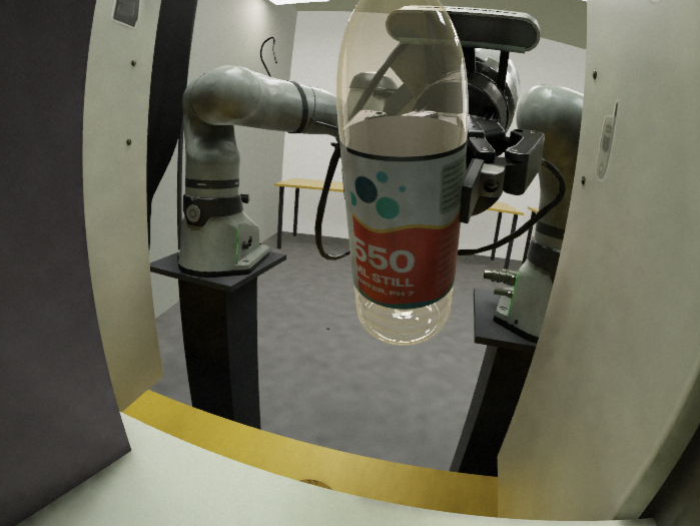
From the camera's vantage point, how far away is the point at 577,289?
27.0cm

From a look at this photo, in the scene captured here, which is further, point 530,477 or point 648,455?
point 530,477

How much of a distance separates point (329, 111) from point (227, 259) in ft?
1.227

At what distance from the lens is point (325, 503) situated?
0.476 feet

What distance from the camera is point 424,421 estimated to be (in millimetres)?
1734

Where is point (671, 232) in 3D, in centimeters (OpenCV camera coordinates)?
(15.1, -1.4, 13.8)

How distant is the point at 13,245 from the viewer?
95mm

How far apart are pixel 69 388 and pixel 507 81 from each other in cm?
37.5

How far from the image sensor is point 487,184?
205 mm

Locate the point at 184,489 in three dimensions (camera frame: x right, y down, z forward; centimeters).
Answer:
(-7.4, 10.0, 14.1)

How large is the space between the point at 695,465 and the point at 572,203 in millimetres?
259

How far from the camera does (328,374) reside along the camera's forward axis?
207.4 centimetres

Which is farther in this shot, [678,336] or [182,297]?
[182,297]

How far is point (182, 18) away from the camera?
54.04 inches

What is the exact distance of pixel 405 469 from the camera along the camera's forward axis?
553mm

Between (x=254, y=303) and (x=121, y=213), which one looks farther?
(x=254, y=303)

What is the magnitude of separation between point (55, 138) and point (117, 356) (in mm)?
398
